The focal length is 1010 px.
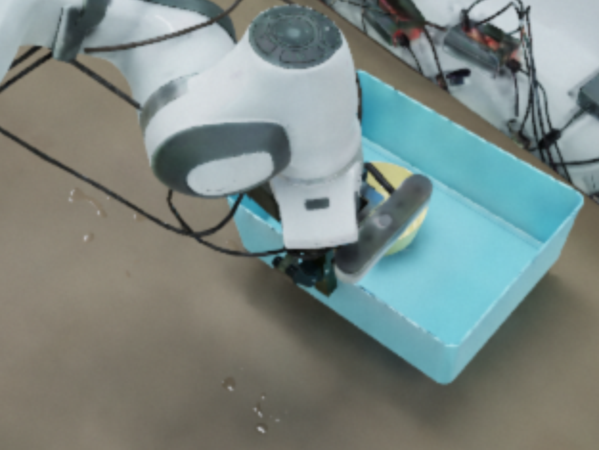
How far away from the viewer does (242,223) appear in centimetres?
115.2

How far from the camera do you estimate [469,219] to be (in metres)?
1.21

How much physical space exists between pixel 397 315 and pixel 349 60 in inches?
12.90

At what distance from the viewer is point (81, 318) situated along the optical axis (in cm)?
121.4

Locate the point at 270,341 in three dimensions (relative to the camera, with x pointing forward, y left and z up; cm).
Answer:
(118.2, 3.4, -13.7)

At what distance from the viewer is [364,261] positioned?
875mm

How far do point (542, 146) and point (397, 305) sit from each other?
334 mm

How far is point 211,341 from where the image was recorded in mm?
1186

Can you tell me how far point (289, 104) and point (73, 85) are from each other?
753 mm

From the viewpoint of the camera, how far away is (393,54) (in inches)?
57.40

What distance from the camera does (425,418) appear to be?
1.11m

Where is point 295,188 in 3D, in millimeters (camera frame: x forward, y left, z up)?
(867, 3, 31)

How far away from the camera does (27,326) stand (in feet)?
3.98

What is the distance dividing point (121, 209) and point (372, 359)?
1.277 ft

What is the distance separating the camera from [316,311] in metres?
1.20

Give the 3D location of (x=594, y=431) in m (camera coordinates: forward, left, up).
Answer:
(1.094, -0.319, -0.224)

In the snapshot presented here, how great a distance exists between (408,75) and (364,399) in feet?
1.67

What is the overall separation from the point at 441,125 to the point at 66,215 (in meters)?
0.49
